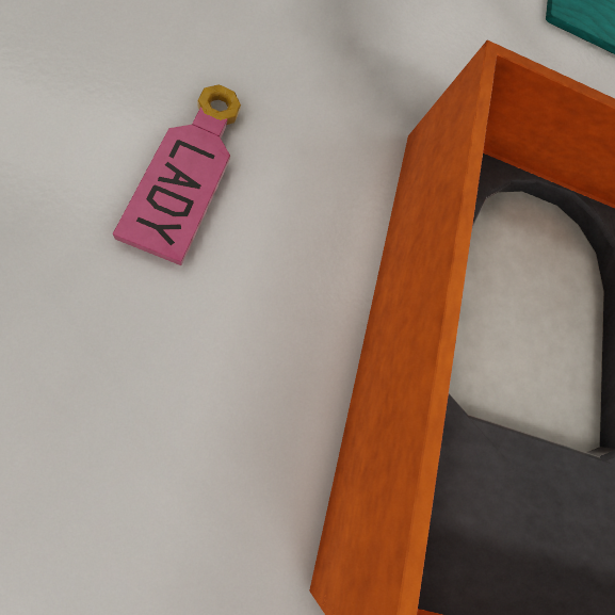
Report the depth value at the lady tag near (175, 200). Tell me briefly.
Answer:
Estimated at 0.125 m.
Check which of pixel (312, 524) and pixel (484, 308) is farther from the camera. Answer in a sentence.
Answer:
It's pixel (484, 308).
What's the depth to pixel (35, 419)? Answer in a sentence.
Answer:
I'd say 0.104 m.
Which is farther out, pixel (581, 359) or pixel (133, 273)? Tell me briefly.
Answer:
Pixel (581, 359), I'd say.
